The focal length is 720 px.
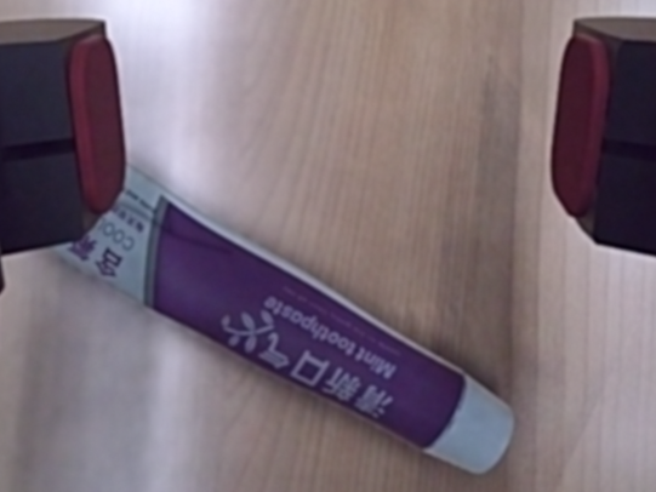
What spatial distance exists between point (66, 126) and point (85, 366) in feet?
0.435

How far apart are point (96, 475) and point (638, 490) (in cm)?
19.9

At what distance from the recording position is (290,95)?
24.9 centimetres

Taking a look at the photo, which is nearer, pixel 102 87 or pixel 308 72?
pixel 102 87

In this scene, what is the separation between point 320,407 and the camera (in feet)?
0.836

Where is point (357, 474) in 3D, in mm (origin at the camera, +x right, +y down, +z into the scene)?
(10, 81, 258)

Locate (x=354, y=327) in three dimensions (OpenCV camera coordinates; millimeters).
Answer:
(9, 27, 235)

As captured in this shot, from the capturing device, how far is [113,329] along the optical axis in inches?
9.51

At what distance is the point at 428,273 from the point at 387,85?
6.9cm

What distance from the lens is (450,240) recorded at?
0.261 m

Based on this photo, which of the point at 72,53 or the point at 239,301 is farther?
the point at 239,301

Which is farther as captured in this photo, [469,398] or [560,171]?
[469,398]

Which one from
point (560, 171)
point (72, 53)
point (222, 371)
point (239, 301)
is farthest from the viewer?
point (222, 371)

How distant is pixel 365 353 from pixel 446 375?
0.029 meters

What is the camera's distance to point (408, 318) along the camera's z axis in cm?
25.9

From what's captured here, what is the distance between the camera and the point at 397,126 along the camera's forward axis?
0.841 feet

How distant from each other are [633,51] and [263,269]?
14.0cm

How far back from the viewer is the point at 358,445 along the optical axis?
0.258 meters

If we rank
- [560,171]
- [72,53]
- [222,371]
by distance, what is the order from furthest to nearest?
1. [222,371]
2. [560,171]
3. [72,53]

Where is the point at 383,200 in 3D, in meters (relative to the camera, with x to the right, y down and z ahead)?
(0.020, -0.016, 0.256)

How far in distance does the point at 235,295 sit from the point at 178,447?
0.200 feet

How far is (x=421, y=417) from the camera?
0.765 ft

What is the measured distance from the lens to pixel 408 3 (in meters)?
0.255
